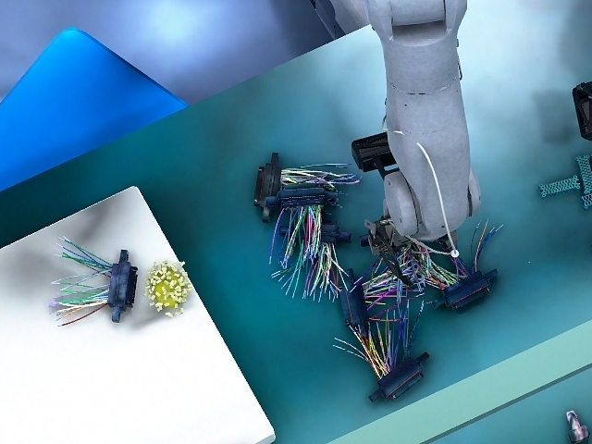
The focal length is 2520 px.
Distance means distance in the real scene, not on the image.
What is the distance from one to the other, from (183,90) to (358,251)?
925 mm

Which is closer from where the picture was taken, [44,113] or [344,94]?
[344,94]

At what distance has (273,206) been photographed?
3233 mm

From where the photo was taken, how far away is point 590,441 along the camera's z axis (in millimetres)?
3147

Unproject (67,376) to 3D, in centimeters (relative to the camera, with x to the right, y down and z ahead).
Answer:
(-28.7, 19.5, 317.0)

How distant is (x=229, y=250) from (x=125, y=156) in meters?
0.189

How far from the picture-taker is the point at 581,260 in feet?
10.559

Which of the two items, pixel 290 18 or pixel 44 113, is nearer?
pixel 44 113

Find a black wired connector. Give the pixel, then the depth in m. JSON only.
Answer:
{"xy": [266, 180], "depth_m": 3.247}

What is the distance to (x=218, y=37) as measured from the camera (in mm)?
4114

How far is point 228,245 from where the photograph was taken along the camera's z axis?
127.95 inches

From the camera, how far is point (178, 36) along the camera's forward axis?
4118 mm

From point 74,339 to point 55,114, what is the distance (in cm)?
55.0

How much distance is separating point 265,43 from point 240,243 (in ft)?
3.000

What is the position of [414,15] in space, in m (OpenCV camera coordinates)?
(0.129, -0.225, 2.742)

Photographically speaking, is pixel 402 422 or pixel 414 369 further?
pixel 414 369

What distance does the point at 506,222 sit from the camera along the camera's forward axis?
10.627ft

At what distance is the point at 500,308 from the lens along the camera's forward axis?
320.5 centimetres
